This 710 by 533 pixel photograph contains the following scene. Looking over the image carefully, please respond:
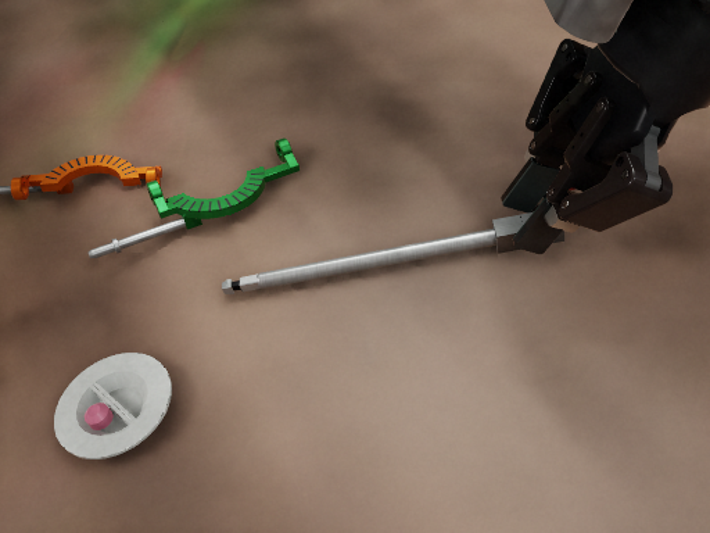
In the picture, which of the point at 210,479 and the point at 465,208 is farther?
the point at 465,208

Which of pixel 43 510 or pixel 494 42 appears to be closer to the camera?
pixel 43 510

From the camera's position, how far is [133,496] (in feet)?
1.46

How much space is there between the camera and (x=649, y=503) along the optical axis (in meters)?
0.38

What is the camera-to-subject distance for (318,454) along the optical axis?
43.9 cm

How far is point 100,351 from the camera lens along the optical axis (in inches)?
20.62

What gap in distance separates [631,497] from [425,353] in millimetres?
140

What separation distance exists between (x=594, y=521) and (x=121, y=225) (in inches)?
15.88

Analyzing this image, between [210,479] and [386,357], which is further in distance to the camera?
[386,357]

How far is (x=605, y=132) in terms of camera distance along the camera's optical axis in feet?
1.40

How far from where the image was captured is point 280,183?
603mm

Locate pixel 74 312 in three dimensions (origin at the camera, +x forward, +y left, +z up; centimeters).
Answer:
(55.3, 19.8, -3.3)

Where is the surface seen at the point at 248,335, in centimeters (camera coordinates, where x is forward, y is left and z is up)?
(50.7, 6.8, -4.4)

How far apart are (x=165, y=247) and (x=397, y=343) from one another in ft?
0.67

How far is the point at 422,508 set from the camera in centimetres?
40.6

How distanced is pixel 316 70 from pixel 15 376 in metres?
0.36

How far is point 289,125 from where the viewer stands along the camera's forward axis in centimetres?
65.1
